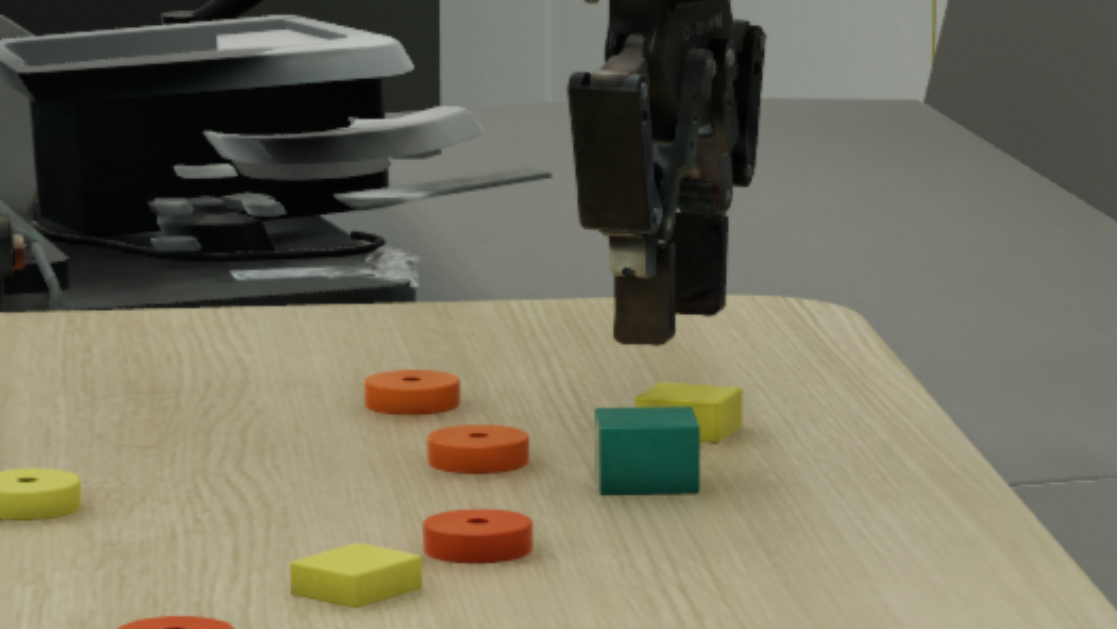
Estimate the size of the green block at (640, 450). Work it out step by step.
True size ≈ 3.6 cm
Endpoints: (594, 450), (700, 450)
Size in pixels = 700 - 594 = 106 px
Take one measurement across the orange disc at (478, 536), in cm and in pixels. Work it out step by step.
True size ≈ 3.6 cm
Endpoints: (423, 536), (533, 536)
Size in pixels = 533 - 423 = 110 px
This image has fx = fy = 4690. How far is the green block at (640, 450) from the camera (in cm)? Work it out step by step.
Distance from the camera = focal length · true size / size in pixels = 4690 · 3.6 / 106 = 159.3 cm
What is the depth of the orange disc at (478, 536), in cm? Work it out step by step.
Distance from the camera = focal length · true size / size in pixels = 4690 · 3.6 / 110 = 153.5 cm
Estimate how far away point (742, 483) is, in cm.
163.6
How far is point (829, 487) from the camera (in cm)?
163.0
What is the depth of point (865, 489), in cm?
162.7
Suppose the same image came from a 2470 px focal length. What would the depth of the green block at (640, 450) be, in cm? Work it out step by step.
Distance from the camera = focal length · true size / size in pixels = 2470 · 3.6 / 106 = 83.9 cm
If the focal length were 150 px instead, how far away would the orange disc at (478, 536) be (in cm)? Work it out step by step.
Distance from the camera = focal length · true size / size in pixels = 150 · 3.6 / 110 = 4.9 cm
